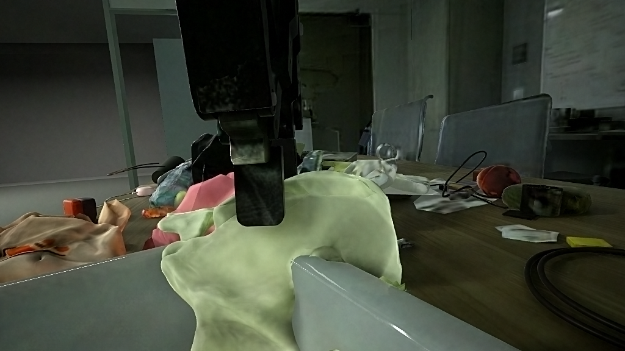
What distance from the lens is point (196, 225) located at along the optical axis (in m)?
0.171

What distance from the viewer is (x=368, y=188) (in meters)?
0.150

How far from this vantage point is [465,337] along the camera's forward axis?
84mm

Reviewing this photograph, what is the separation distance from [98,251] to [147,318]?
0.197 metres

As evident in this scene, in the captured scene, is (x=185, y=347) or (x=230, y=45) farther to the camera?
(x=185, y=347)

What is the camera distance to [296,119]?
0.201 metres

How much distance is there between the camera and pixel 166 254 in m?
0.159

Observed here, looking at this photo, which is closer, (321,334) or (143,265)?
(321,334)

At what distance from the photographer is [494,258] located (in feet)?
1.152

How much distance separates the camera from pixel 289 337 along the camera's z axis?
0.148 meters

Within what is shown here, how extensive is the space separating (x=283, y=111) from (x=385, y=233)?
9.2cm

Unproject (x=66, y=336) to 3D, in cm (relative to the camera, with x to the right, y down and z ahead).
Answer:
(-12.4, 8.2, 14.8)

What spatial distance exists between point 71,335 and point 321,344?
0.128 m

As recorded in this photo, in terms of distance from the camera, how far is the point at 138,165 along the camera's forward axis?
106.0 cm

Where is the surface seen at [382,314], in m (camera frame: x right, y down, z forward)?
(0.024, 0.047, 0.100)

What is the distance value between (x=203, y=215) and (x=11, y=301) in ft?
0.303
